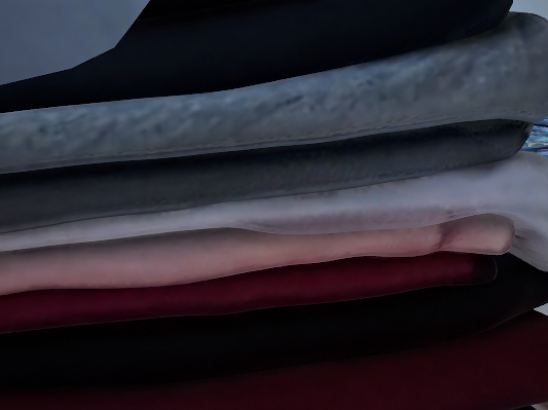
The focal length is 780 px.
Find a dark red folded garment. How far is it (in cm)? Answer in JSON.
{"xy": [61, 305], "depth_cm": 19.8}
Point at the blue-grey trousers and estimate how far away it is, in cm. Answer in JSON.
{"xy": [511, 67], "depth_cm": 20.3}
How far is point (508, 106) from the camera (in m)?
0.209
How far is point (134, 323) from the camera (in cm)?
22.0
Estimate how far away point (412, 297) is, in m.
0.237
